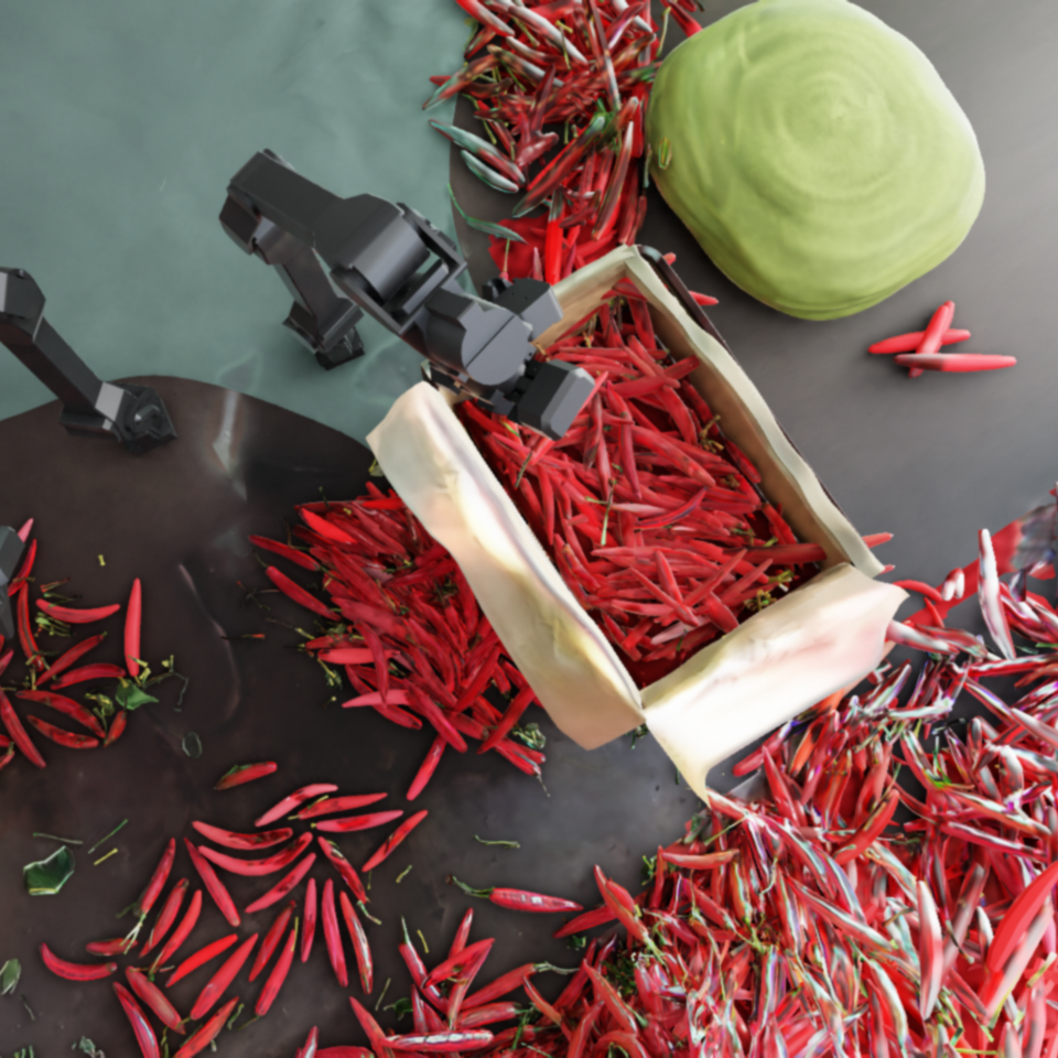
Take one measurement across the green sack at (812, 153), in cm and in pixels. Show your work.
Actual size ≈ 42.4 cm
Edge pixels: (722, 17), (901, 288)
Size in the image = √((901 - 722)² + (288 - 17)²) = 325 px
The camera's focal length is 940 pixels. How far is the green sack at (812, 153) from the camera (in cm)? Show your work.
Distance = focal length × actual size / size in the image = 940 × 42.4 / 325 = 122.6 cm
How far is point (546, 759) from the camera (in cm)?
119.2
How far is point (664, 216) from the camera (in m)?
1.310
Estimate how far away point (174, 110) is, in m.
1.361
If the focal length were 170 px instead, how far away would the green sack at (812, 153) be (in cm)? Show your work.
Distance = focal length × actual size / size in the image = 170 × 42.4 / 325 = 22.2 cm
